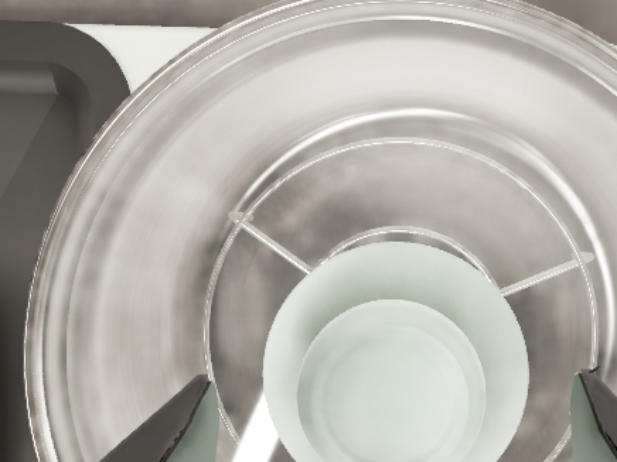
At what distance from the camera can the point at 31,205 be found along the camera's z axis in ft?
0.921

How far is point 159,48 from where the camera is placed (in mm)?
267

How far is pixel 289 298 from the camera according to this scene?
0.153m

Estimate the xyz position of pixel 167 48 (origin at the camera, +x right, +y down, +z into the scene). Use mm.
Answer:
(-44, -57, 267)

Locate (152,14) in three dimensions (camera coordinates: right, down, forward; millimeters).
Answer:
(-59, -83, 327)

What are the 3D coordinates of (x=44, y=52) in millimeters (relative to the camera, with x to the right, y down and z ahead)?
(-83, -56, 271)

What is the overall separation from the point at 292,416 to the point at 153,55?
0.506 ft

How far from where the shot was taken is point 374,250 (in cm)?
15.0

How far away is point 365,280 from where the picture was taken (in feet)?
0.487

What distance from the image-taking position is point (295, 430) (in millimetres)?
151

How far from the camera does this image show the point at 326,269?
0.152 metres

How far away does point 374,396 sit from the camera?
12.4 cm

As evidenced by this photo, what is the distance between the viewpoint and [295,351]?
15.0 centimetres
